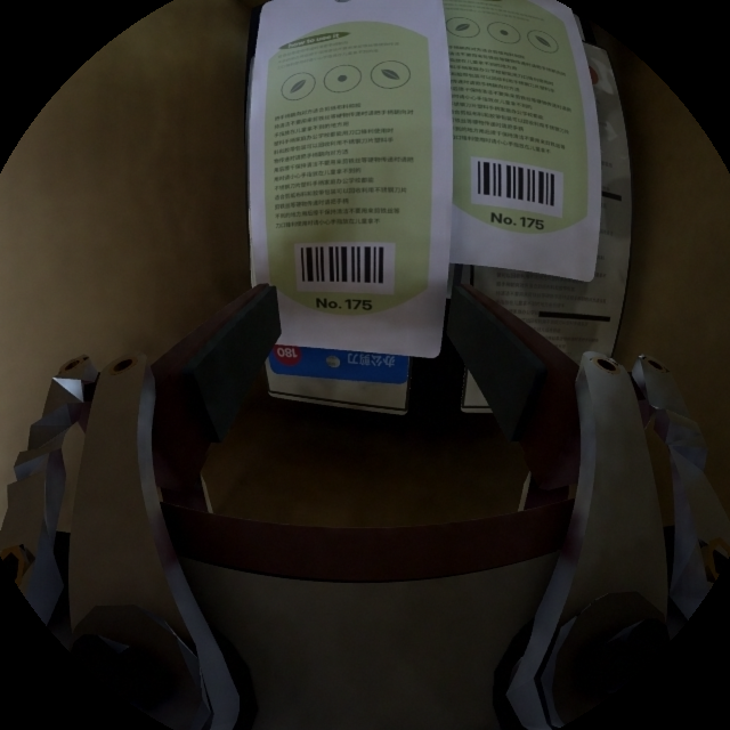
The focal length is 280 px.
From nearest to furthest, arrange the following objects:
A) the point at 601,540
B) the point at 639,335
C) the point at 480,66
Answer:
the point at 601,540
the point at 480,66
the point at 639,335

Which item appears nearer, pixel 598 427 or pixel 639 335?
pixel 598 427

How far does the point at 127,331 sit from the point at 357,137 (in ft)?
0.39

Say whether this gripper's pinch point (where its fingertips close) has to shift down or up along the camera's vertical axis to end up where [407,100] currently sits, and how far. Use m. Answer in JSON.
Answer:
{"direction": "up", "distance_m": 0.073}

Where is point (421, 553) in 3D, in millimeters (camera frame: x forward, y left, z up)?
(19, -5, -16)

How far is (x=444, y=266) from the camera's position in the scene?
10.0 centimetres

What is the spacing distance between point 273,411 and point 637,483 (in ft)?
0.62

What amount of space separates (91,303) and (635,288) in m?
0.25

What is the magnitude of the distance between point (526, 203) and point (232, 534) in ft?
0.44

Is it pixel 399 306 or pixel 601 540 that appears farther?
pixel 399 306

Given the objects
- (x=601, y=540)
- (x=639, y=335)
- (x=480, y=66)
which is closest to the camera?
(x=601, y=540)

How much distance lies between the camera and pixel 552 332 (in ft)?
0.40

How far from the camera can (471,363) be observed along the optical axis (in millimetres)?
81

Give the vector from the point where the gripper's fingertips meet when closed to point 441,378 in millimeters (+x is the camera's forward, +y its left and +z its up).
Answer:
(67, -49, -32)

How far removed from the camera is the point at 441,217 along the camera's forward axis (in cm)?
9.2

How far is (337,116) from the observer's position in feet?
0.26

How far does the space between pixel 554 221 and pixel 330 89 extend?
0.11 meters

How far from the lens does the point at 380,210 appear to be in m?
0.10

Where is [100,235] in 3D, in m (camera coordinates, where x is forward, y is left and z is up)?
(0.066, 0.100, 0.049)

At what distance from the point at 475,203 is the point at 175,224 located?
13.6cm

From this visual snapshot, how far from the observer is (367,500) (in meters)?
0.12

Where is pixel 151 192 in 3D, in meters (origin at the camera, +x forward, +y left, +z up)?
(0.084, 0.095, 0.077)

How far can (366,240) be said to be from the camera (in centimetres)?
10.1

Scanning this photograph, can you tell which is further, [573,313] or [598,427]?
[573,313]

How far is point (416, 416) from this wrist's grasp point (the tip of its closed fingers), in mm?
94

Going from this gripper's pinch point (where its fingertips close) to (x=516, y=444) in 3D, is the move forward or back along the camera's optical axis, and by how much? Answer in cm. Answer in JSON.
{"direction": "forward", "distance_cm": 3.9}

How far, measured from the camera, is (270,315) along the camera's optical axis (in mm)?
92
